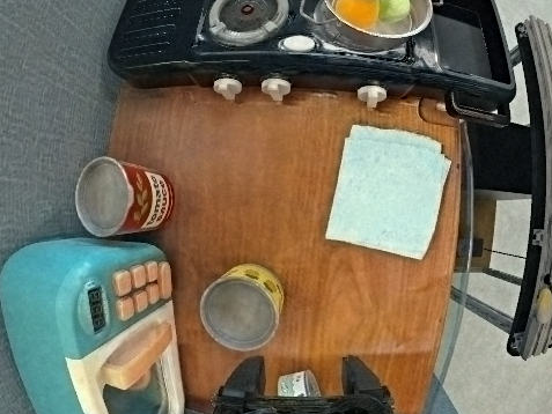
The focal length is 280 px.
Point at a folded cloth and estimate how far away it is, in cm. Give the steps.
Position in the image: (410, 168)
Opposite edges: (376, 248), (402, 130)
Size in the image = sqrt((402 - 376)**2 + (248 - 130)**2) = 121 px
Actual size ~ 12.1 cm
Distance from the camera = focal length * actual size / size in the image = 280 * 12.1 / 121 = 28.0 cm
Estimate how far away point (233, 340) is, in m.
0.212
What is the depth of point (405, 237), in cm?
26.1
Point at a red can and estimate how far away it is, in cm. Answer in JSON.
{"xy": [127, 211], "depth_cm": 18.5}
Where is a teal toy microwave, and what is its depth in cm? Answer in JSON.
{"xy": [63, 345], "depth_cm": 11.0}
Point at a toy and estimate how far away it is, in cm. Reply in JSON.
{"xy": [350, 6], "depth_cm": 19.3}
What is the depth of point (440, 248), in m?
0.265
